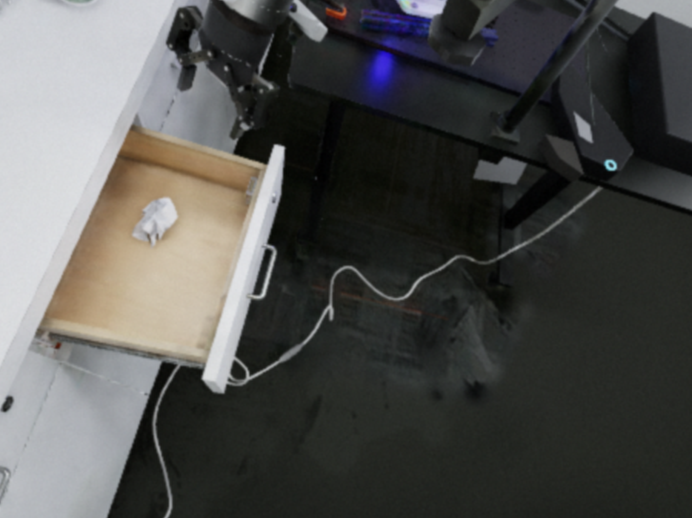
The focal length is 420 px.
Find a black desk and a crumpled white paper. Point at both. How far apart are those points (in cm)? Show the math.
Black desk: at (479, 80), depth ≈ 91.3 cm
Crumpled white paper: at (165, 217), depth ≈ 72.9 cm
Difference in the image plane ≈ 67.6 cm
Depth difference = 91.3 - 72.9 = 18.4 cm
Distance = √(difference in the image plane² + depth difference²) = √(67.6² + 18.4²) = 70.1 cm
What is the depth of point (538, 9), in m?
1.032
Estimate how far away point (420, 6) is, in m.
0.849
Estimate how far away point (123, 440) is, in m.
1.076
